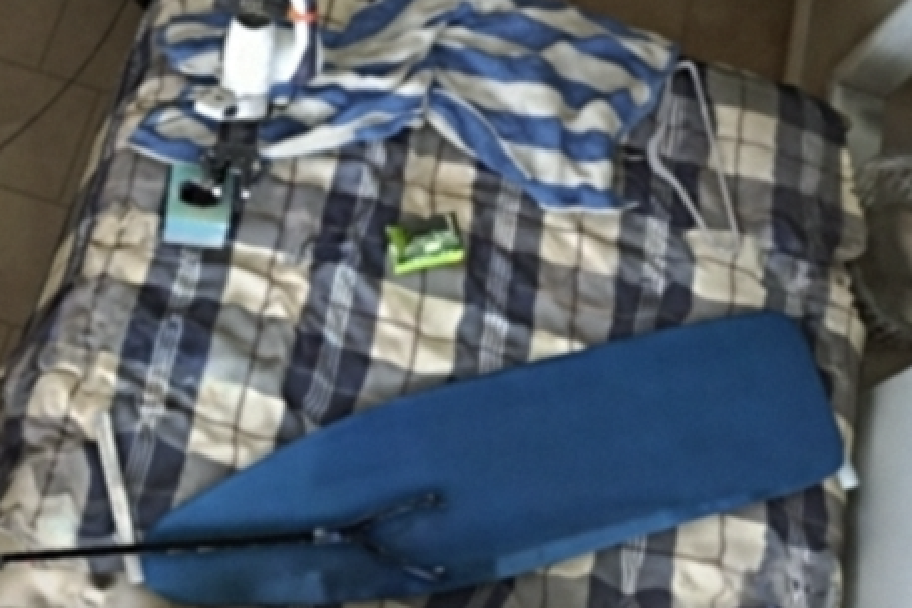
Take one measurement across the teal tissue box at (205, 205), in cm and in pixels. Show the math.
Physical size ≈ 11.2 cm
Endpoints: (168, 201), (230, 209)
Size in pixels = √((230 - 168)² + (209 - 201)²) = 63 px
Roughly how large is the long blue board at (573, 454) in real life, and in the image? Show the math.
Physical size ≈ 135.8 cm
Endpoints: (126, 571), (823, 389)
Size in pixels = √((823 - 126)² + (571 - 389)²) = 720 px
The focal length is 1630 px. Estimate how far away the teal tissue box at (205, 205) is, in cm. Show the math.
Distance = focal length × physical size / size in pixels = 1630 × 11.2 / 63 = 289.8 cm
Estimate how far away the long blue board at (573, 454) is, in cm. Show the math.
Distance = focal length × physical size / size in pixels = 1630 × 135.8 / 720 = 307.4 cm
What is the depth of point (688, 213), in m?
3.293
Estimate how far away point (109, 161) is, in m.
3.224
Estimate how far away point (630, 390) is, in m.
3.094
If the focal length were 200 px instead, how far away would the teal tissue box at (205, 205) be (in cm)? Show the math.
Distance = focal length × physical size / size in pixels = 200 × 11.2 / 63 = 35.6 cm
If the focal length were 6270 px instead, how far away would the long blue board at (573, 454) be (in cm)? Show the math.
Distance = focal length × physical size / size in pixels = 6270 × 135.8 / 720 = 1182.6 cm
